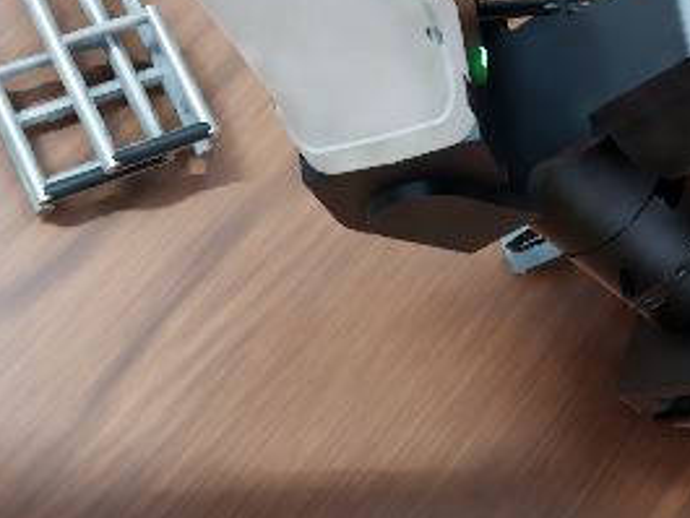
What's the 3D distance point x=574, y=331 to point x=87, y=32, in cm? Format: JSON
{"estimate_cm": 22.7}
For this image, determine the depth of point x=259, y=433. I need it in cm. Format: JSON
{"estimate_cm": 68.6}
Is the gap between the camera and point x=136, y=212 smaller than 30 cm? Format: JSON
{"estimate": false}
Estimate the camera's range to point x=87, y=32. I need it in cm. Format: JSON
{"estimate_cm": 71.0}
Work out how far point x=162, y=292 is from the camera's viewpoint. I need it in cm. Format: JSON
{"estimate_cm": 70.0}
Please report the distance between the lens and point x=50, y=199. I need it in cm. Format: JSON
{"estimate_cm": 69.1}
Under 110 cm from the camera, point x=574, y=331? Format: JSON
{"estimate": true}
